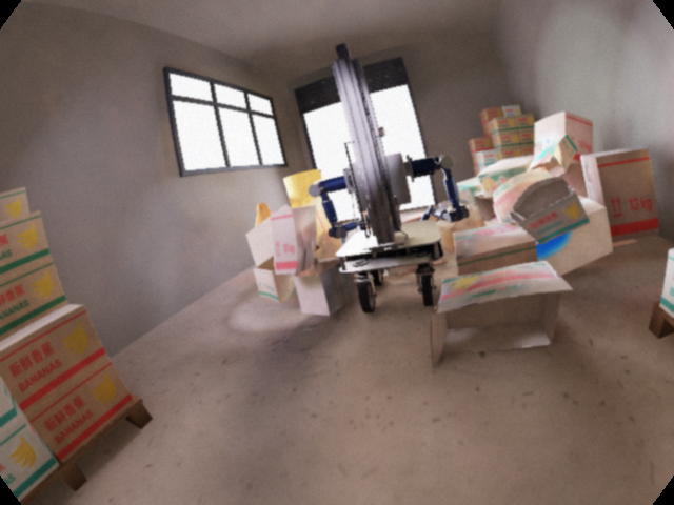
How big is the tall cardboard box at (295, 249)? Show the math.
Actual size: about 31.4 cm
Edges: (292, 208), (298, 272)
Size in the image = sqrt((298 - 292)^2 + (272 - 208)^2) = 64 px
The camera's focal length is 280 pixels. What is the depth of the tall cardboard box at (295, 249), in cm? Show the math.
Distance = focal length * actual size / size in the image = 280 * 31.4 / 64 = 137.4 cm
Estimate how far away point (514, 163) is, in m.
1.717
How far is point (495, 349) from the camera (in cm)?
86.8
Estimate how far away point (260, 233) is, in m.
1.799
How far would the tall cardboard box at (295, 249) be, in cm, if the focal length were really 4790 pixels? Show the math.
Distance = focal length * actual size / size in the image = 4790 * 31.4 / 64 = 2350.1 cm
